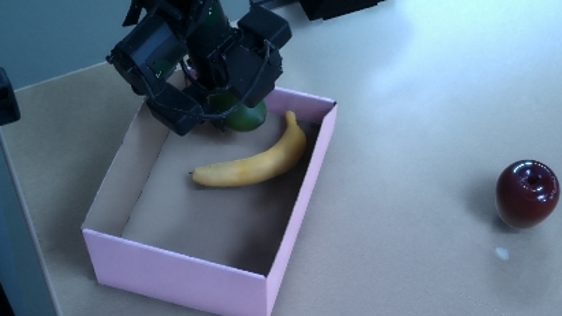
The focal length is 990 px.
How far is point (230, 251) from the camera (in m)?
1.174
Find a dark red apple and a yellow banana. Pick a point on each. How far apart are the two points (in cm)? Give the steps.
Dark red apple: at (538, 190), depth ≈ 114.4 cm
Yellow banana: at (278, 156), depth ≈ 121.7 cm
Offset in the image plane ≈ 30.6 cm
Depth offset = 121.7 − 114.4 = 7.3 cm
Total distance = √(offset in the image plane² + depth offset²) = √(30.6² + 7.3²) = 31.5 cm
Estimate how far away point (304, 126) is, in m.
1.290
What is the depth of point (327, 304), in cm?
113.9
